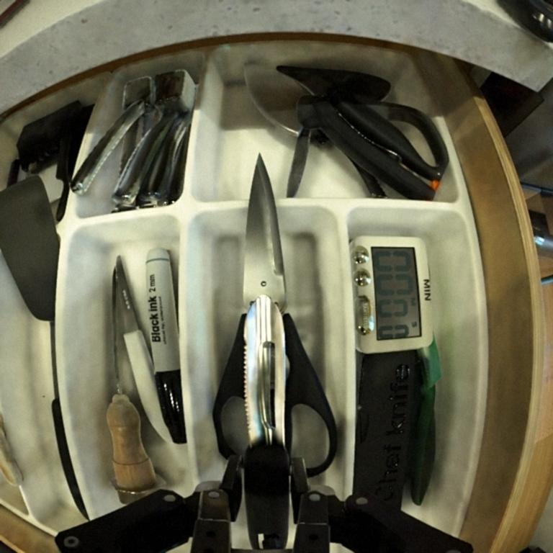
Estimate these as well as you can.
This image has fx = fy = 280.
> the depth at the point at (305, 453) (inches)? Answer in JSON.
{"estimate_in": 6.8}
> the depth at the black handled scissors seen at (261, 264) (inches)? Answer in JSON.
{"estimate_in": 6.0}
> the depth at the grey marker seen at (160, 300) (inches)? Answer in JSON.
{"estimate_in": 6.9}
